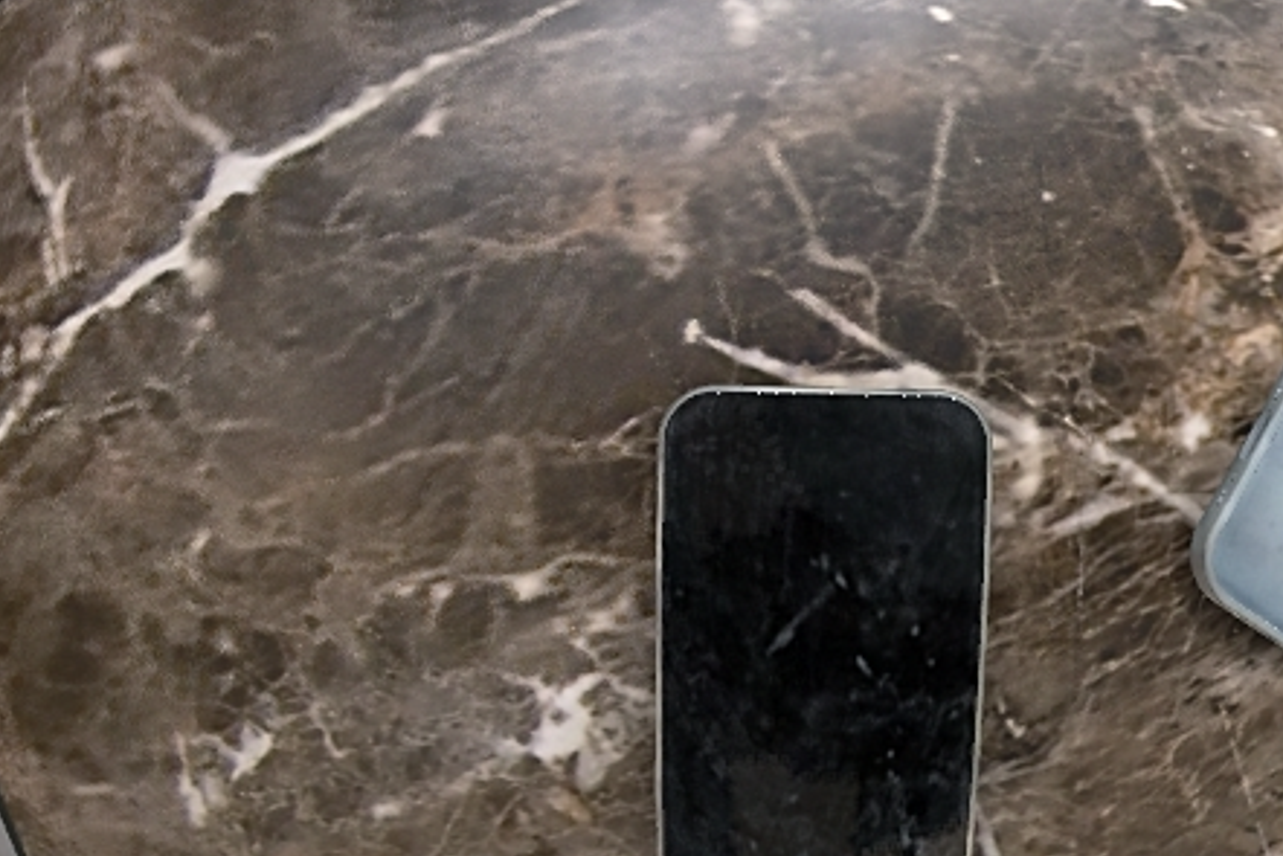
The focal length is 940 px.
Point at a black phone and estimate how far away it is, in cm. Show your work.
Location: (761, 578)
Endpoints: (656, 694), (984, 694)
Size in pixels = 984 − 656 = 328 px
Actual size ≈ 7.1 cm
Distance = focal length × actual size ÷ size in pixels = 940 × 7.1 ÷ 328 = 20.3 cm
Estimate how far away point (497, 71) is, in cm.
20.8
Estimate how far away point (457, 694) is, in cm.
20.8
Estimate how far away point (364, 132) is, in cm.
20.9
